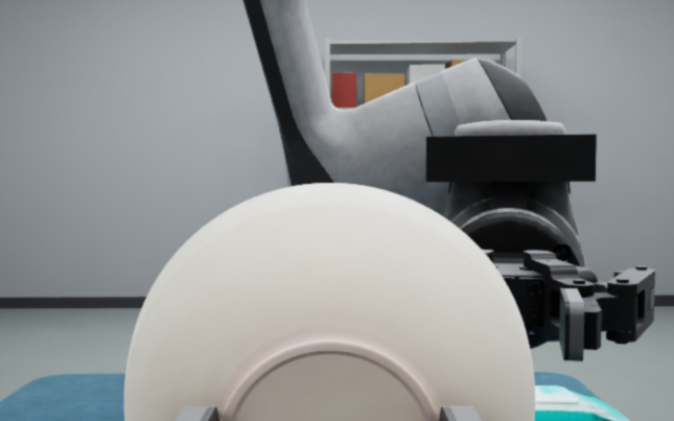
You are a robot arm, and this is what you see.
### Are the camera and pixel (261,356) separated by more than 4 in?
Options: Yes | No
Yes

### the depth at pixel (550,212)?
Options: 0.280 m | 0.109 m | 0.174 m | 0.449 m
0.449 m

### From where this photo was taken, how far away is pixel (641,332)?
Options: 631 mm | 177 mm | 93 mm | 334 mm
334 mm

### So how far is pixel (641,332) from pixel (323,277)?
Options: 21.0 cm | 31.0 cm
21.0 cm

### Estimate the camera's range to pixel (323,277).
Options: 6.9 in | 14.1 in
6.9 in

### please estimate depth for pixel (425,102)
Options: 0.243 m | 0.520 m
0.520 m

